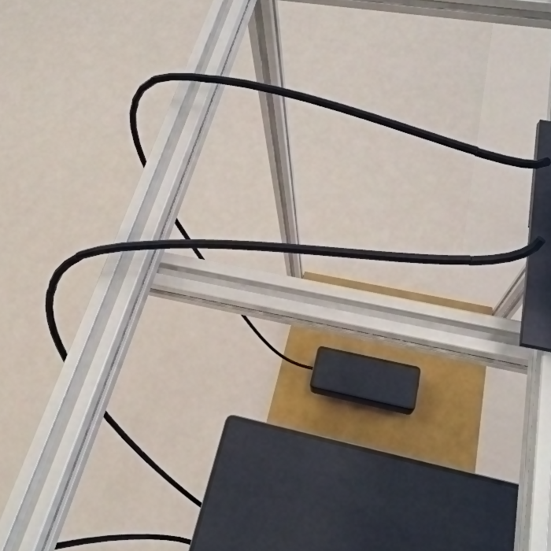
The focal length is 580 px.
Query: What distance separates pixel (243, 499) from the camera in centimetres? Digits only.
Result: 46
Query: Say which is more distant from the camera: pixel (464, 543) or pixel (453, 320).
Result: pixel (464, 543)
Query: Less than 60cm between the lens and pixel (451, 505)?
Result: yes
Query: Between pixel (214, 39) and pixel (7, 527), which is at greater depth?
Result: pixel (214, 39)
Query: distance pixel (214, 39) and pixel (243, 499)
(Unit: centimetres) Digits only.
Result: 34
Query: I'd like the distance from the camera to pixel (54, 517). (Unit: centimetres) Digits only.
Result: 26
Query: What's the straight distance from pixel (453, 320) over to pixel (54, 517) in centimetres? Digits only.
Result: 21
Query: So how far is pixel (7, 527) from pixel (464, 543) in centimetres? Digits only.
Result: 33
